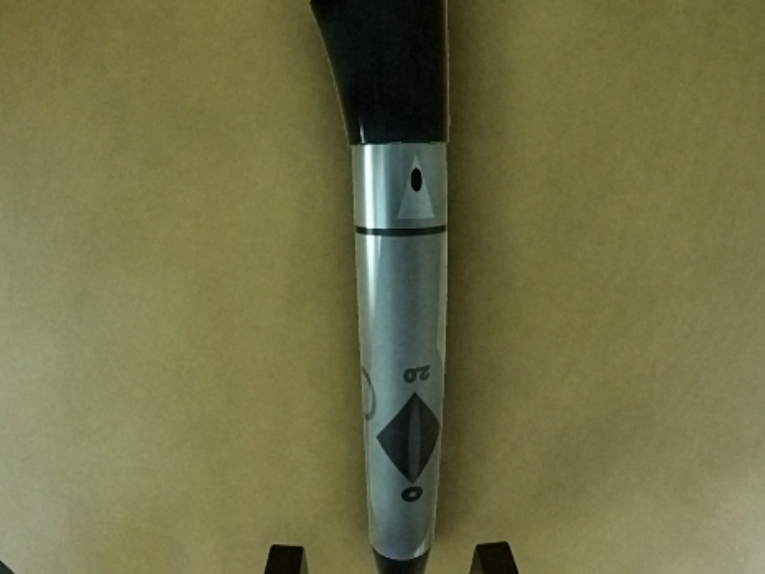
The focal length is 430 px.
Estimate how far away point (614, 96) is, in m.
0.069
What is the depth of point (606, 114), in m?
0.070
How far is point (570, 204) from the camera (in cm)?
7.6
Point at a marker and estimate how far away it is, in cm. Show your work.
Pixel: (412, 337)
Edges: (360, 363), (443, 363)
Span in pixels = 443 - 360 = 83 px
Real span ≈ 1.4 cm
Distance from the camera = focal length · real span / span in pixels = 430 · 1.4 / 83 = 7.3 cm
